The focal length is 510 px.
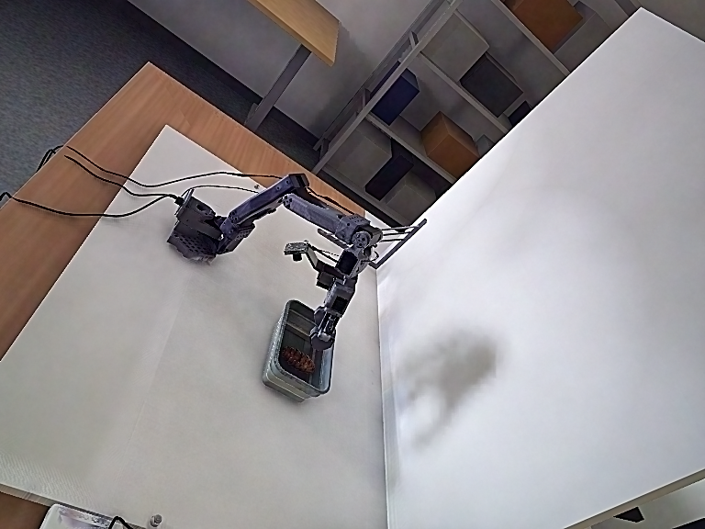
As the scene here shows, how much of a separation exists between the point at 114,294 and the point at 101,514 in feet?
1.025

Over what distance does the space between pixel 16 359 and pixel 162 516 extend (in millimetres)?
258

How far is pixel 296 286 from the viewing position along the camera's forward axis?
41.86 inches

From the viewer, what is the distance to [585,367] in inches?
26.48

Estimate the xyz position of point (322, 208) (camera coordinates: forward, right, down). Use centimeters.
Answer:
(79.9, -4.7, -8.7)

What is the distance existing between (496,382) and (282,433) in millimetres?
341

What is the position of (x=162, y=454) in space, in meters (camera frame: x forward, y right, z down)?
(0.659, -0.244, 0.244)

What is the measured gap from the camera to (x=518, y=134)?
109.6cm

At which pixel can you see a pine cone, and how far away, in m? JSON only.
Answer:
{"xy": [304, 360], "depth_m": 0.888}

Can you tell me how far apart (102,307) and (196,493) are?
29.3cm

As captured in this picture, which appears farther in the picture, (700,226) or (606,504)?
(700,226)

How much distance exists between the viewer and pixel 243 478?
71.1 cm

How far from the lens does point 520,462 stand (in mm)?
680

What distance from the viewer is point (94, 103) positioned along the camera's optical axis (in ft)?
7.342

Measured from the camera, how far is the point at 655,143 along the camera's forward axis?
30.25 inches

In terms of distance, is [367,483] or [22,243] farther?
[367,483]

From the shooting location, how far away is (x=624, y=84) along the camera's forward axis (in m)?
0.896

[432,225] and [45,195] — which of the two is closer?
[45,195]
